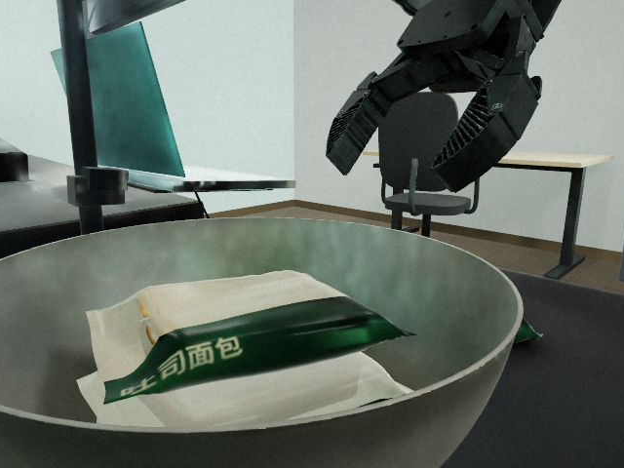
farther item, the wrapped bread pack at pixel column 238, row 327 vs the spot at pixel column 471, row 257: The spot at pixel column 471, row 257
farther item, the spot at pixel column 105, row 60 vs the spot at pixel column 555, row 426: The spot at pixel column 105, row 60
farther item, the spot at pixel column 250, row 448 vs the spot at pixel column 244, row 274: The spot at pixel column 244, row 274
